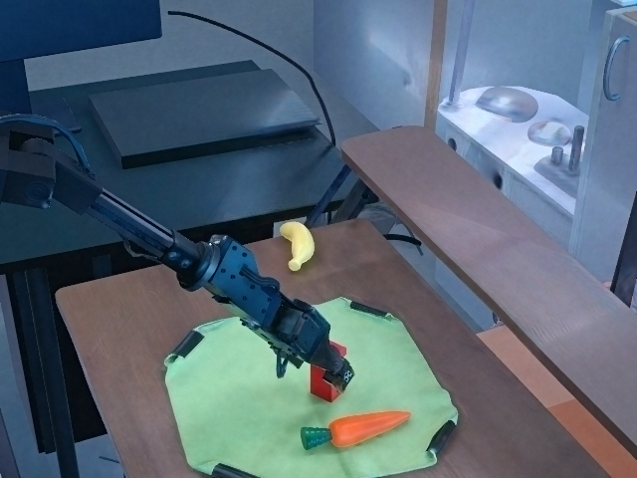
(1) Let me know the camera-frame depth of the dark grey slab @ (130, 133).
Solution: 181 cm
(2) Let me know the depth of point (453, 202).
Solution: 126 cm
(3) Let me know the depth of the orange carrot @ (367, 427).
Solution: 108 cm
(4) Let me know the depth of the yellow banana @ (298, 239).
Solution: 137 cm
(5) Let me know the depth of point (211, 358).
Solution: 120 cm
